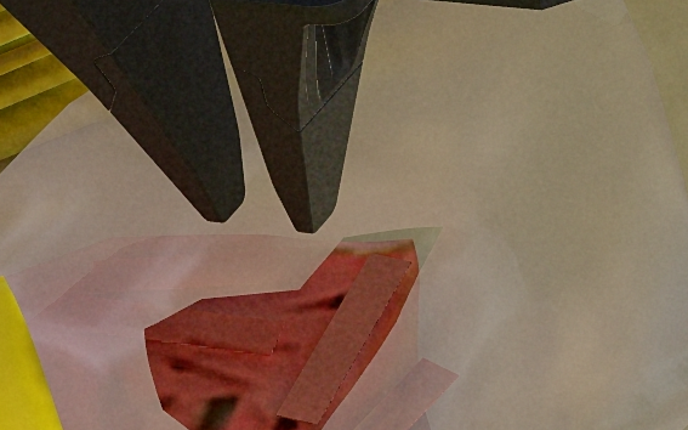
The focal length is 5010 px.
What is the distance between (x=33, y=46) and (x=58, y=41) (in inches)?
6.00

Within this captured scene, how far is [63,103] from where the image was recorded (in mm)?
1154

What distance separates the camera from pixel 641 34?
1.131 meters

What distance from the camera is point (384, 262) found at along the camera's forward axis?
108.9cm

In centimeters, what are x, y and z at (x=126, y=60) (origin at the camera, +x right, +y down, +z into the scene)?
(-4.3, -3.0, 98.4)

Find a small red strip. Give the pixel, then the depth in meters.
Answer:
(359, 303), 1.082 meters

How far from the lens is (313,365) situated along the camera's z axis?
1071 millimetres

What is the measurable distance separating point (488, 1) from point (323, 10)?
1.45 inches

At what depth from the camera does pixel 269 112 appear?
975 mm

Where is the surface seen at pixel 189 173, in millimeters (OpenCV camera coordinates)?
(-31, -8, 1004)

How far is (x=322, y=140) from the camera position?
99.1 cm

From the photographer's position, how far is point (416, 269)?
3.577ft

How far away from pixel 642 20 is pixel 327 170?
0.156m

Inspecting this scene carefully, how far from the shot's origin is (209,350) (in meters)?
1.083
